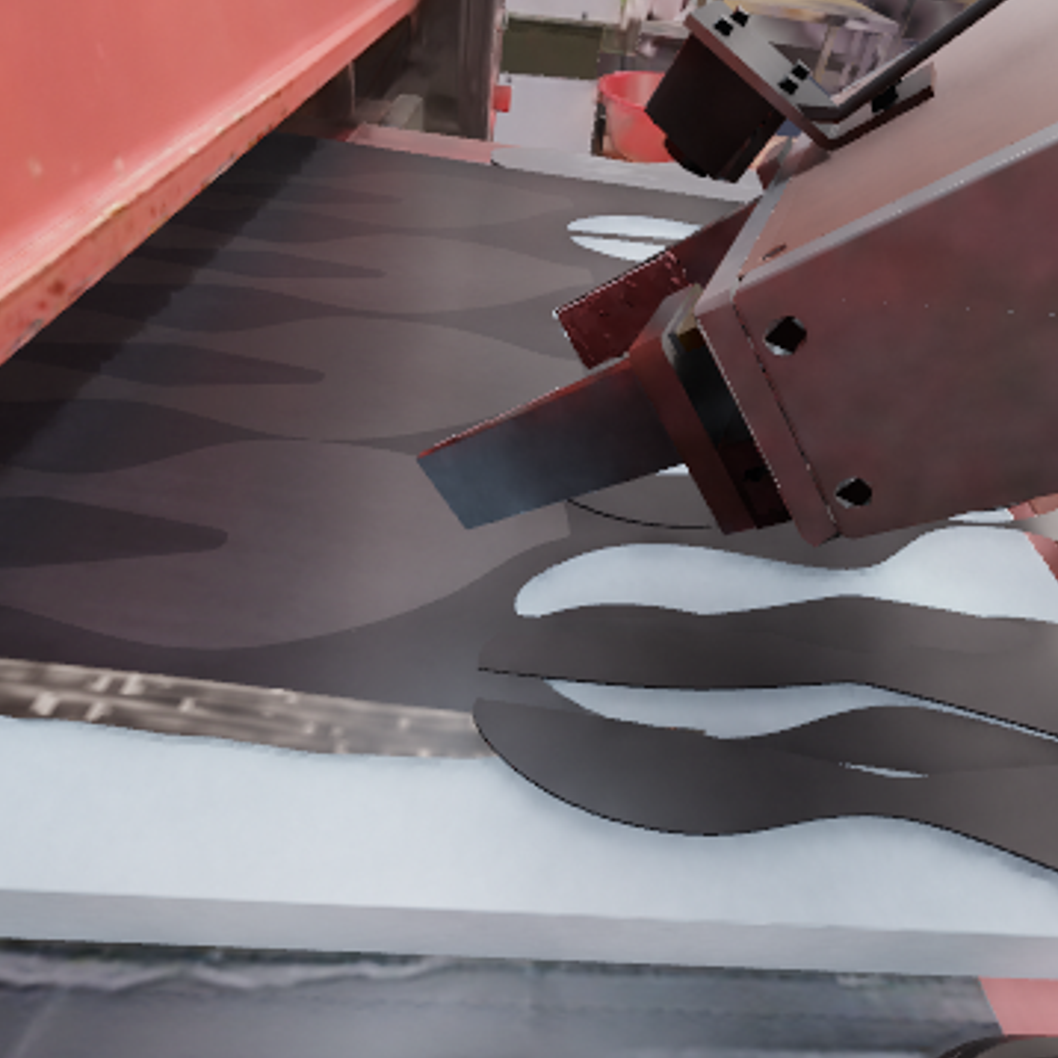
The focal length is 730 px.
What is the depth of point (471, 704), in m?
0.24
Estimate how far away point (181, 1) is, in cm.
38.4
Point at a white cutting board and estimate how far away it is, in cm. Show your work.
Pixel: (385, 849)
Edge pixels: (356, 950), (363, 753)
Size in the image = √((363 - 356)² + (950 - 753)²) = 197 px
Real size ≈ 5.6 cm
Depth = focal length · real size / size in the image = 730 · 5.6 / 197 = 20.8 cm
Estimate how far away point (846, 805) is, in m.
0.22
